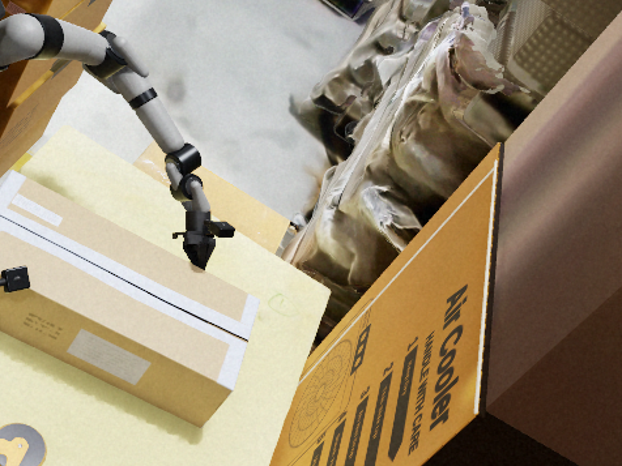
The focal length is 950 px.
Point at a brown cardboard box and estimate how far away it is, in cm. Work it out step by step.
Position in the image: (147, 340)
Edge pixels: (70, 365), (138, 235)
Size in the image = √((138 - 70)² + (365 - 235)²) = 147 px
True size ≈ 29.7 cm
Depth = focal length × true size / size in the image = 950 × 29.7 / 147 = 191.9 cm
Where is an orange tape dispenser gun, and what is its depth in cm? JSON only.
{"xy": [4, 456], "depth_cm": 162.0}
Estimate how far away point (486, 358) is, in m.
1.363
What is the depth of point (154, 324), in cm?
188.5
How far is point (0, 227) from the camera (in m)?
1.848
